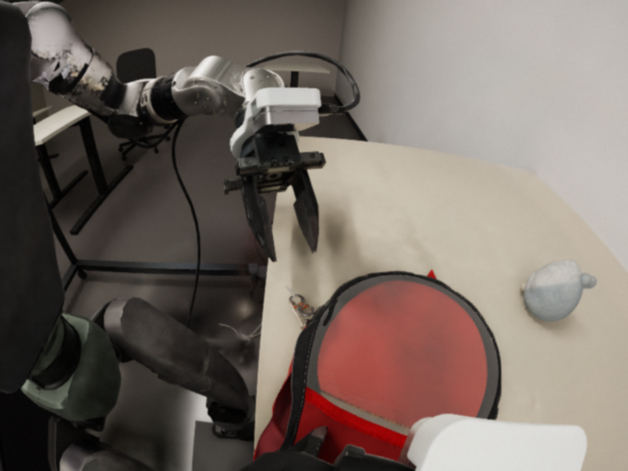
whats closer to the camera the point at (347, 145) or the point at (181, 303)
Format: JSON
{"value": "point at (347, 145)"}

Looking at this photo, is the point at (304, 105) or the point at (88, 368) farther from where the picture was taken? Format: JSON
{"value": "point at (88, 368)"}

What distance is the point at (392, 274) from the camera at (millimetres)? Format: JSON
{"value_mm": 265}

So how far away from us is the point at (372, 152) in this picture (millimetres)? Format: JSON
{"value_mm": 575}

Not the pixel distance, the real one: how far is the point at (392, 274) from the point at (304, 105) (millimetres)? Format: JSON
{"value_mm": 180}

